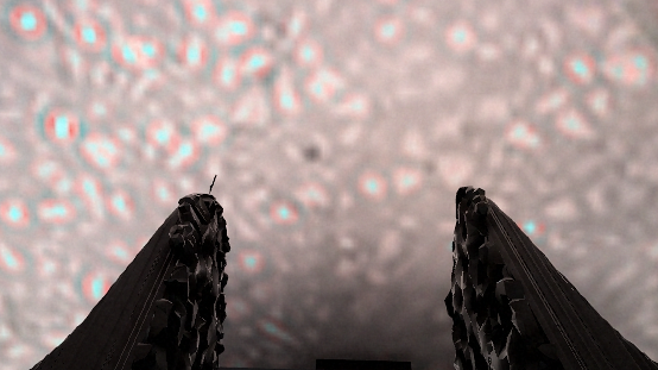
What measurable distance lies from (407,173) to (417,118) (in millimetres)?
21

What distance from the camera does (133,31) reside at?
0.265 m

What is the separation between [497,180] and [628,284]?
2.67 inches

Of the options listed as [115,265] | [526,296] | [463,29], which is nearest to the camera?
[526,296]

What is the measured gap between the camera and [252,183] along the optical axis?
284 millimetres

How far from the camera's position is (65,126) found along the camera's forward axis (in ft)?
0.910

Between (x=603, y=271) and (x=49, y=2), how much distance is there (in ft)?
0.739

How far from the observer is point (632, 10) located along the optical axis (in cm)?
26.0

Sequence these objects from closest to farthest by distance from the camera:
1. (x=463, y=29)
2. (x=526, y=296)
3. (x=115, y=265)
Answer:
(x=526, y=296), (x=463, y=29), (x=115, y=265)

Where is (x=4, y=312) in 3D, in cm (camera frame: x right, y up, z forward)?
(-12.9, -5.1, 30.5)

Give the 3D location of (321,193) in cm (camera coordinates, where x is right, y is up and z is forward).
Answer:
(-0.3, -0.3, 28.5)

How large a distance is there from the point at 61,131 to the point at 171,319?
0.219 m

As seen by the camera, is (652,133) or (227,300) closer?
(652,133)

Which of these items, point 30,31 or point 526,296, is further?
point 30,31

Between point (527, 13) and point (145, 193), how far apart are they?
15.2cm

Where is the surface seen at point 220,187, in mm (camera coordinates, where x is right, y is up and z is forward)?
(-40, -1, 285)

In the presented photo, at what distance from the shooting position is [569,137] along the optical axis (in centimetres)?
27.6

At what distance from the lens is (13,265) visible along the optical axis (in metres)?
0.297

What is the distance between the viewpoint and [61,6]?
0.262 m

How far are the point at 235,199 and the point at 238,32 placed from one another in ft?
0.204

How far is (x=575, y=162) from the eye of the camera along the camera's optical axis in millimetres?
279

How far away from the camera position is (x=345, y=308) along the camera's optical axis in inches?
11.87
